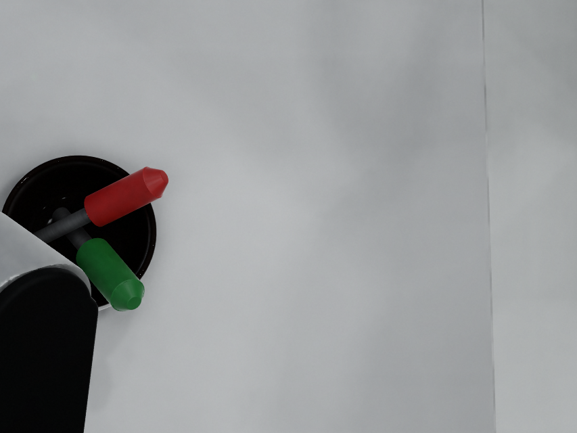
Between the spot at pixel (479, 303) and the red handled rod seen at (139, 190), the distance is 5.0 inches.
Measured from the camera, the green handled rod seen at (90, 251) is 25.7 inches away.
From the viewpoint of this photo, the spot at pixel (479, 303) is 27.3 inches away.
